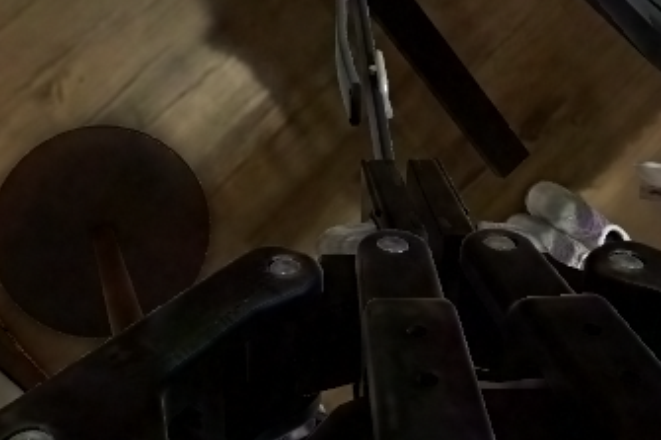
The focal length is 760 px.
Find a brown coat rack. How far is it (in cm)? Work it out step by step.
Location: (77, 249)
Opposite edges: (2, 287), (189, 167)
Span in pixels = sqrt((189 - 2)^2 + (287 - 167)^2) = 222 px
Real span: about 39.2 cm
Distance = focal length * real span / span in pixels = 760 * 39.2 / 222 = 134.2 cm
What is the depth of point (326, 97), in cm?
150.6
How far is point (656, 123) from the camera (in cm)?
172.9
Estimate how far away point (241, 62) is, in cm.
145.2
